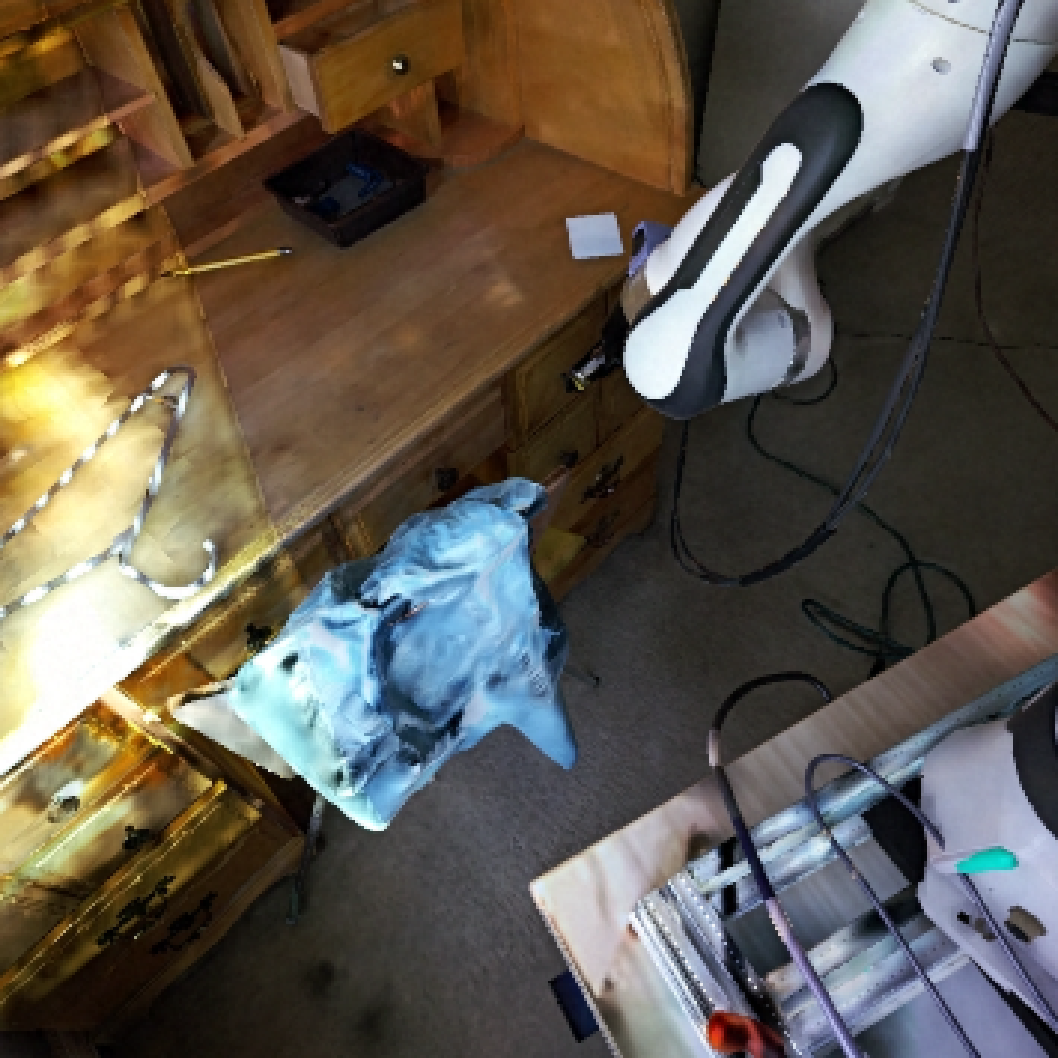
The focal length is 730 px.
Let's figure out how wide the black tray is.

17.8 cm

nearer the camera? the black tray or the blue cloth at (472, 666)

the blue cloth

